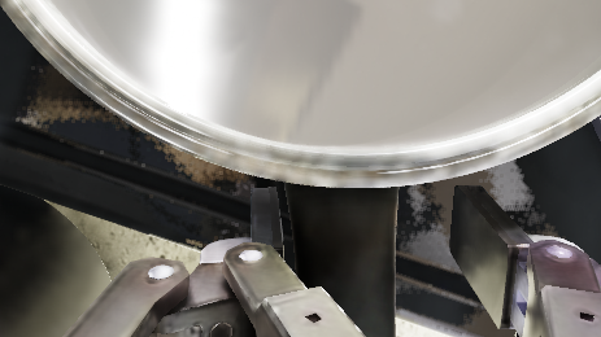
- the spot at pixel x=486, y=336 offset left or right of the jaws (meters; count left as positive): -0.056
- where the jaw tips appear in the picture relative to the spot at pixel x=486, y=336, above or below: above
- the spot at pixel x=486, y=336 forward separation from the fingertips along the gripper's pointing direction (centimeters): 3.0
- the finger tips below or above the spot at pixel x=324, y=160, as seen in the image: below
